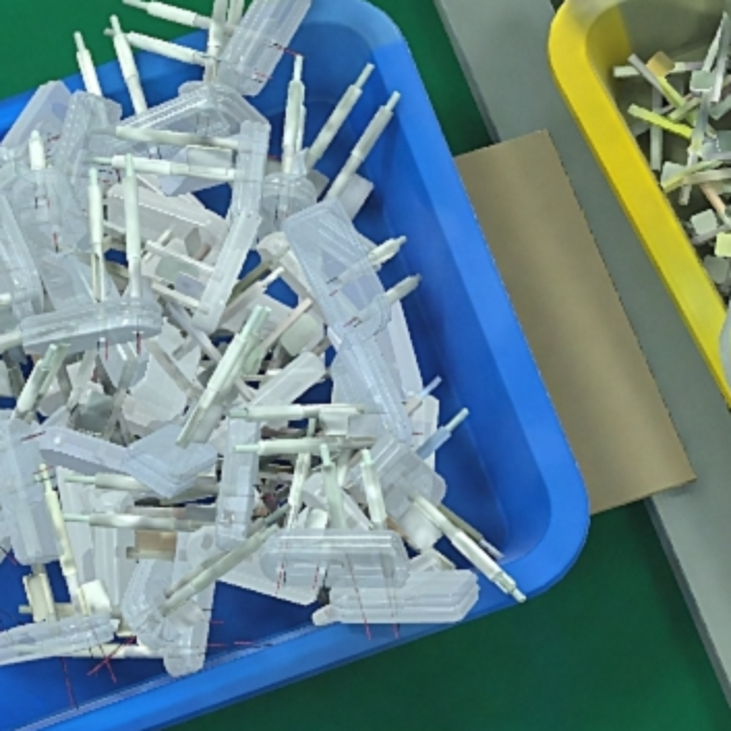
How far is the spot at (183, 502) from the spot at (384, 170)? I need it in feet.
0.5 ft or so.
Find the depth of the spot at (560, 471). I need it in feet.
Looks like 4.0 ft.
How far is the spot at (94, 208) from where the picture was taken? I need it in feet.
About 3.9 ft.
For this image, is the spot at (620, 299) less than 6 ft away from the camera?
Yes
